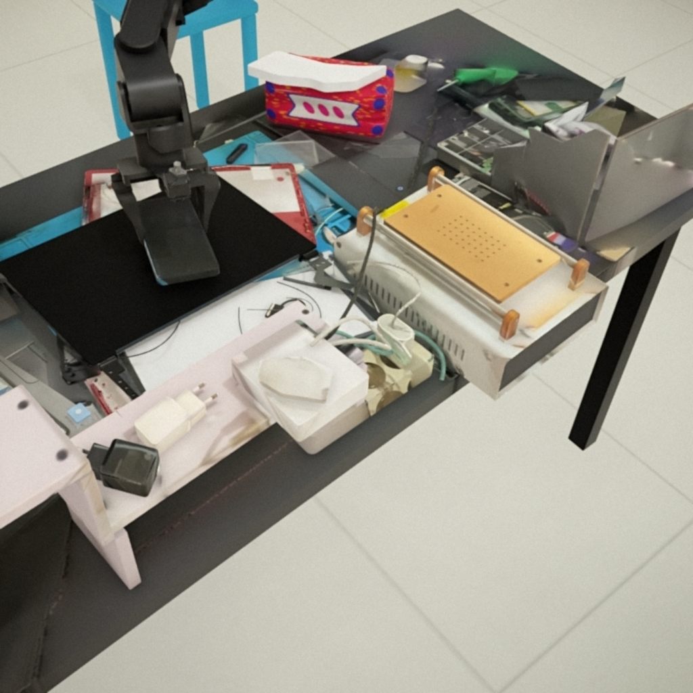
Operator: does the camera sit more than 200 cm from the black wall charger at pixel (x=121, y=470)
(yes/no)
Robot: no
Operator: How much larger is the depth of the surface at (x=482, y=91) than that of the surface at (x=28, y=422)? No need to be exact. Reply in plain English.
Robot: My estimate is 75 cm.
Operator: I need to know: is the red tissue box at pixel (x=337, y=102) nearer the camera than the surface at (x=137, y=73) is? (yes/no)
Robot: no
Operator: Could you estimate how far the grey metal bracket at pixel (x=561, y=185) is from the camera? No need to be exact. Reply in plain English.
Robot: Somewhere near 116 cm.
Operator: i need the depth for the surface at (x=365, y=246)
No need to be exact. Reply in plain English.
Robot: Close to 108 cm.
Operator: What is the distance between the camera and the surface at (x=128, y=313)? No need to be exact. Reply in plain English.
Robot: Estimated at 104 cm.
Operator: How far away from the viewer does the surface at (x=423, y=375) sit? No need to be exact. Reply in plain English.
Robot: 103 cm from the camera.
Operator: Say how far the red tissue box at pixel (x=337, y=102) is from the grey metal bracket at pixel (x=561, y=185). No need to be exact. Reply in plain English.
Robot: 38 cm
